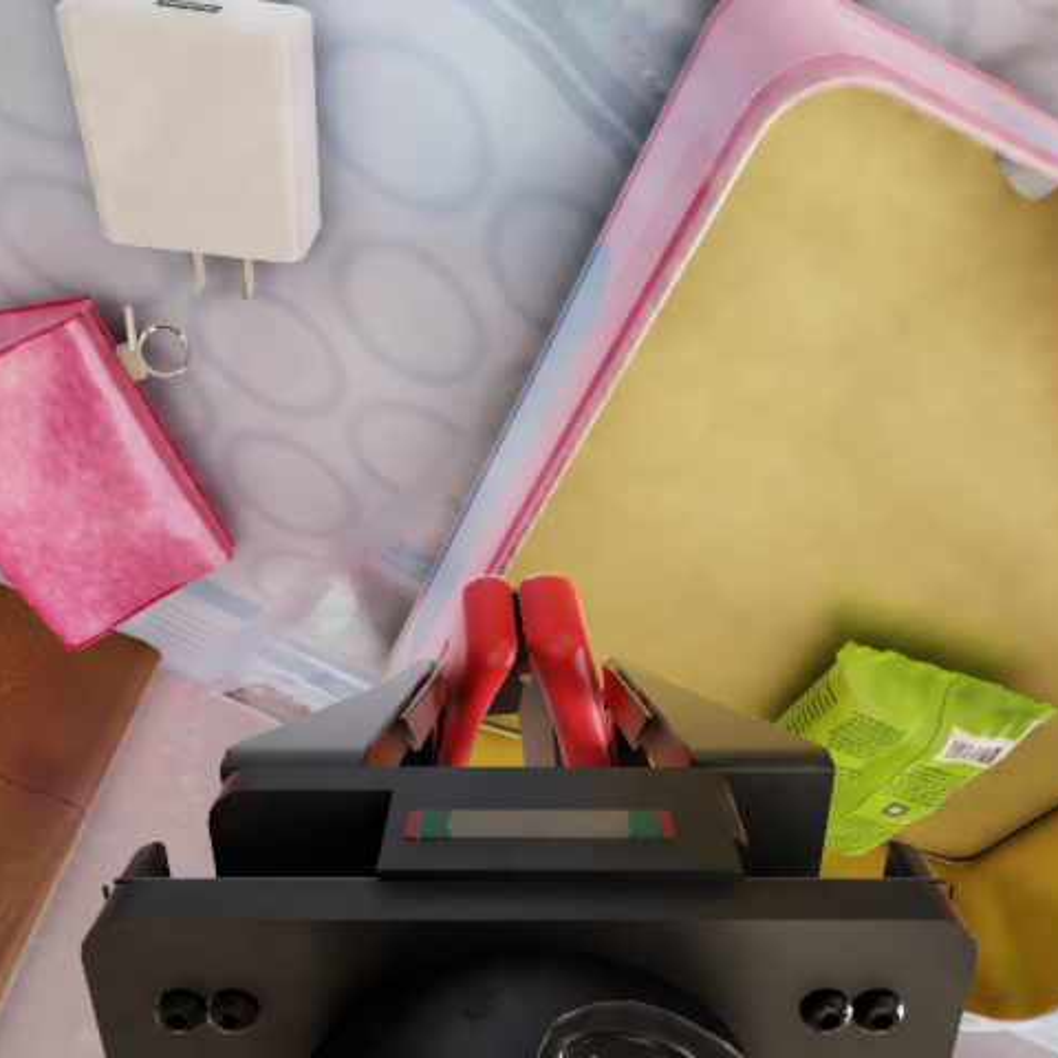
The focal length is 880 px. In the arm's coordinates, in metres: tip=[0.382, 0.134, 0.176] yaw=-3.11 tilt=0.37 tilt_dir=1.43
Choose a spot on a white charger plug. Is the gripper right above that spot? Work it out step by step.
White charger plug: at (188, 106)
Where the gripper would land: (543, 460)
Error right in the image ≈ -0.077 m
Error up in the image ≈ 0.103 m
Image right, in the arm's axes = (cos(yaw), sin(yaw)) = (cos(-3.11), sin(-3.11)) = (-1.000, -0.032)
Image up, in the arm's axes = (-sin(yaw), cos(yaw)) = (0.032, -1.000)
Move = error right * image right + error up * image up = -0.077 * (-1.000, -0.032) + 0.103 * (0.032, -1.000) = (0.080, -0.101) m
Goal = tip + move = (0.382, 0.134) + (0.080, -0.101) = (0.462, 0.033) m
Distance to move = sqrt(0.080^2 + (-0.101)^2) = 0.129 m
Lined up (within 0.02 m)? 0.129 >= 0.02, so no
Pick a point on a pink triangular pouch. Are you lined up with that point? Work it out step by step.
Pink triangular pouch: at (49, 494)
Where the gripper would land: (543, 460)
Error right in the image ≈ -0.137 m
Error up in the image ≈ 0.004 m
Image right, in the arm's axes = (cos(yaw), sin(yaw)) = (cos(-3.11), sin(-3.11)) = (-1.000, -0.032)
Image up, in the arm's axes = (-sin(yaw), cos(yaw)) = (0.032, -1.000)
Move = error right * image right + error up * image up = -0.137 * (-1.000, -0.032) + 0.004 * (0.032, -1.000) = (0.137, 0.000) m
Goal = tip + move = (0.382, 0.134) + (0.137, 0.000) = (0.519, 0.134) m
Distance to move = sqrt(0.137^2 + 0.000^2) = 0.137 m
Lined up (within 0.02 m)? 0.137 >= 0.02, so no
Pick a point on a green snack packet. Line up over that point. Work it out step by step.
Green snack packet: at (904, 706)
Where the gripper would land: (543, 460)
Error right in the image ≈ 0.124 m
Error up in the image ≈ -0.082 m
Image right, in the arm's axes = (cos(yaw), sin(yaw)) = (cos(-3.11), sin(-3.11)) = (-1.000, -0.032)
Image up, in the arm's axes = (-sin(yaw), cos(yaw)) = (0.032, -1.000)
Move = error right * image right + error up * image up = 0.124 * (-1.000, -0.032) + (-0.082) * (0.032, -1.000) = (-0.127, 0.078) m
Goal = tip + move = (0.382, 0.134) + (-0.127, 0.078) = (0.255, 0.212) m
Distance to move = sqrt((-0.127)^2 + 0.078^2) = 0.149 m
Lined up already (within 0.02 m)? 0.149 >= 0.02, so no
